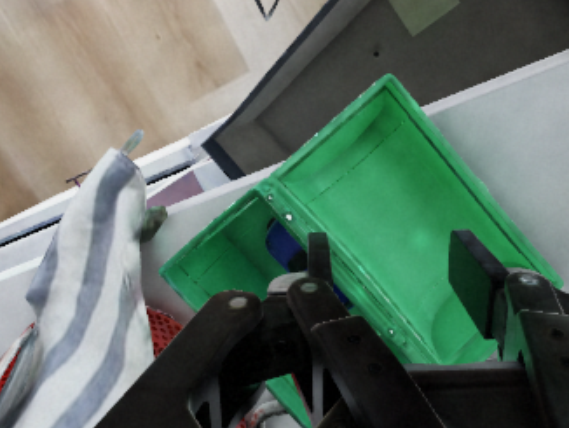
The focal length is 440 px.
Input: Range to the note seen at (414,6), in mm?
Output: 372 mm
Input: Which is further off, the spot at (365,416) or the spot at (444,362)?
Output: the spot at (444,362)
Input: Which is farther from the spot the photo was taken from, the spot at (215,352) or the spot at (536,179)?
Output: the spot at (536,179)
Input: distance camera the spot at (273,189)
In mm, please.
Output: 201 mm
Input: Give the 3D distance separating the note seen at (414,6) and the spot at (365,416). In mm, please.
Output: 385 mm
